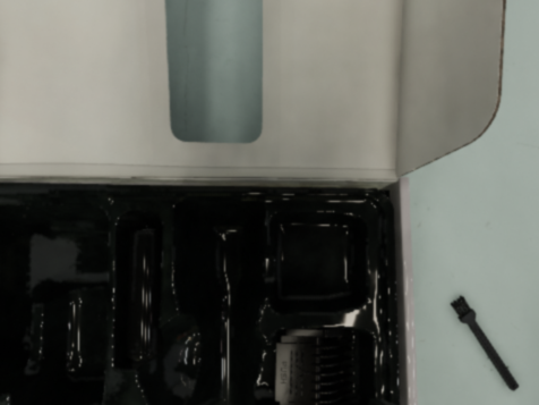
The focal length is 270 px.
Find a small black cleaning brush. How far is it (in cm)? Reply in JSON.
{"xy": [486, 344], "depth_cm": 20.4}
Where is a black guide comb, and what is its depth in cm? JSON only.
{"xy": [294, 365], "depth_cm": 15.1}
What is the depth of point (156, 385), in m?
0.15
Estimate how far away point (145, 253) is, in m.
0.14
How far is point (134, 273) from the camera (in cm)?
14.3
